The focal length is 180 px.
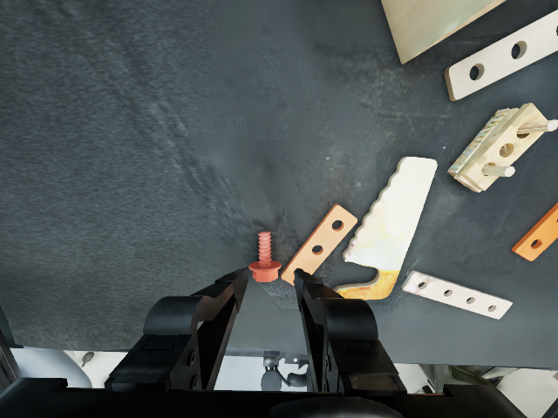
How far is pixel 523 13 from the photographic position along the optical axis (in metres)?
0.152

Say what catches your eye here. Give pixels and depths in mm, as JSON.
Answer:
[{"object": "orange flat strip", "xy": [549, 223], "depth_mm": 204}, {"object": "flat wooden strip", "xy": [495, 58], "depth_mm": 156}, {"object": "wooden block", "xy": [491, 150], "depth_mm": 164}, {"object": "red slotted toy screw", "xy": [261, 267], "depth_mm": 187}]

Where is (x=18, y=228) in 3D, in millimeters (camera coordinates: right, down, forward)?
(-281, 21, 198)

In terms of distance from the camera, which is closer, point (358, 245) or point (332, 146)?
point (332, 146)

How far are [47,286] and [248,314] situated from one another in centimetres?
24.3

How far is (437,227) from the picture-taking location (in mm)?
208

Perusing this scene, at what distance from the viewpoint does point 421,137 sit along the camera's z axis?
0.587 feet

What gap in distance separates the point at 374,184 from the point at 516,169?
0.485ft

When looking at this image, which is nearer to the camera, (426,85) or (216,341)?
(216,341)

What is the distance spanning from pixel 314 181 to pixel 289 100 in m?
0.079

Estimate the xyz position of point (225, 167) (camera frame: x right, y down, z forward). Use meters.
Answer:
(-0.054, -0.042, 0.184)

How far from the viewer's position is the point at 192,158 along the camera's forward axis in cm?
18.0

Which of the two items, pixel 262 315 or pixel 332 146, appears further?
pixel 262 315

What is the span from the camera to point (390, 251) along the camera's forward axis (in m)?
0.207

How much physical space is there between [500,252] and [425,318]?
4.72 inches

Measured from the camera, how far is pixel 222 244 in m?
0.208

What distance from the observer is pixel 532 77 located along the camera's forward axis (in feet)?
0.545

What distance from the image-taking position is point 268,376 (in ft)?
0.798
